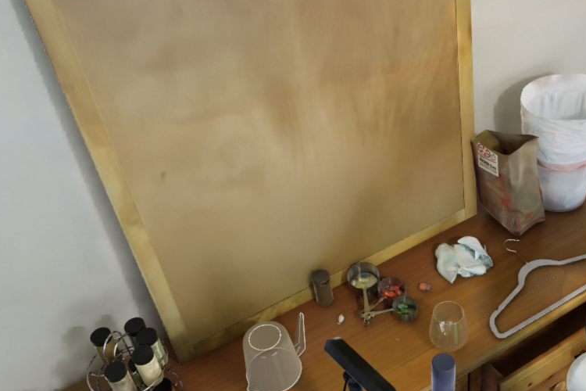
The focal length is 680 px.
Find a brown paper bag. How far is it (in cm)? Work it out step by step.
Position in the image: (509, 168)
Edge pixels: (504, 132), (511, 232)
Span in pixels = sqrt((511 - 504)^2 + (232 - 132)^2) = 100 px
Actual span: about 27.2 cm
Depth = focal length * actual span / span in pixels = 680 * 27.2 / 100 = 185.0 cm
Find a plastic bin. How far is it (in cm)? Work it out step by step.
Position in the image: (552, 113)
Edge pixels: (569, 73), (569, 210)
Span in pixels = 210 - 73 = 137 px
Actual span: about 37.1 cm
Depth = focal length * actual span / span in pixels = 680 * 37.1 / 137 = 184.1 cm
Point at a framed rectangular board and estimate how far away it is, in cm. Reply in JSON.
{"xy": [296, 91], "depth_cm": 144.6}
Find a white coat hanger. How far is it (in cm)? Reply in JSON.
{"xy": [525, 269], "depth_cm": 174.7}
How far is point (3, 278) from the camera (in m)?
1.41
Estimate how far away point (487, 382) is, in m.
1.73
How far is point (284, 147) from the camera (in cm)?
149.7
